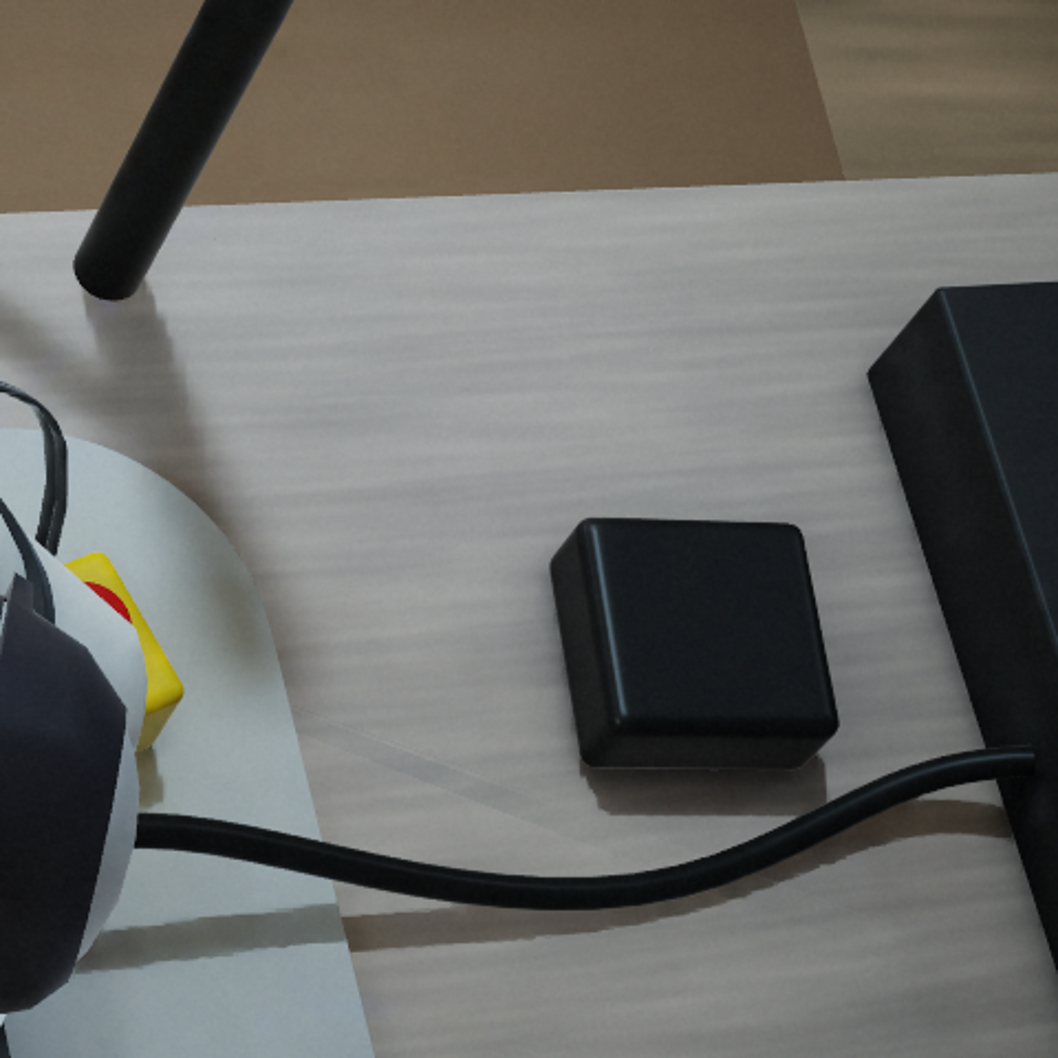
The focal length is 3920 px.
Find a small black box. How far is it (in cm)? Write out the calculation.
Position in the image: (664, 633)
Edge pixels: (562, 642), (824, 642)
Apparent size = 824 - 562 = 262 px
Actual size: about 12.7 cm
Depth = focal length * actual size / apparent size = 3920 * 12.7 / 262 = 190.0 cm
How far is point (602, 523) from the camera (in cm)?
188.2
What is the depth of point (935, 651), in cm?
197.7
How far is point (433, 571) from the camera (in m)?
1.899
